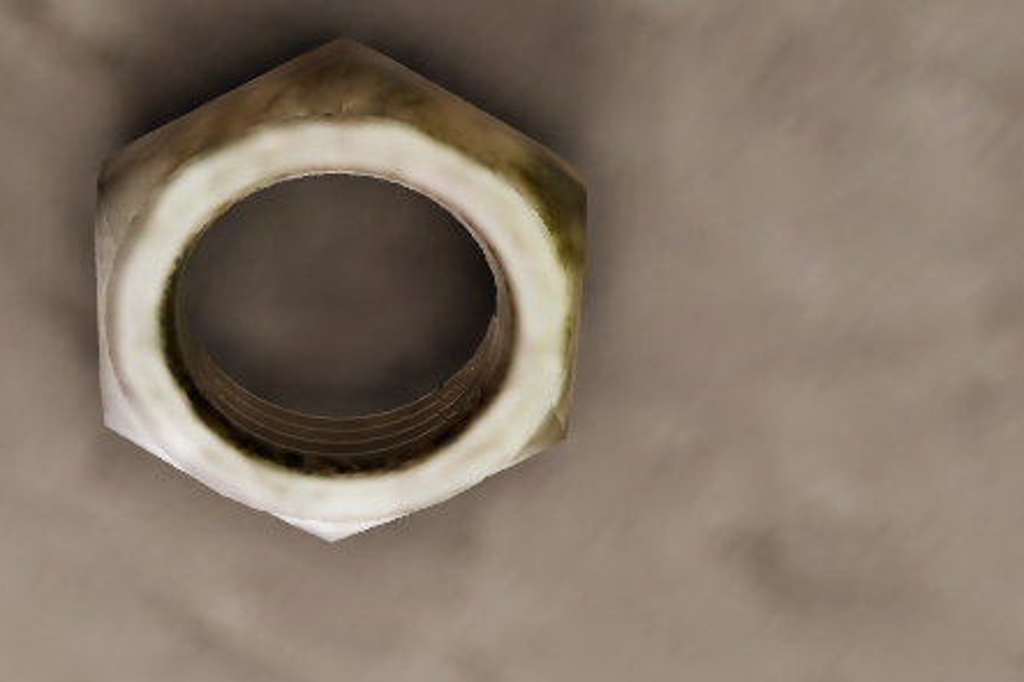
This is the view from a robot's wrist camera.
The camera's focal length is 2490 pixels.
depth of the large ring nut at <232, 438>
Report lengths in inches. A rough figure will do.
7 inches

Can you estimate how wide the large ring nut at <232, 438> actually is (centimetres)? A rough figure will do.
3 centimetres

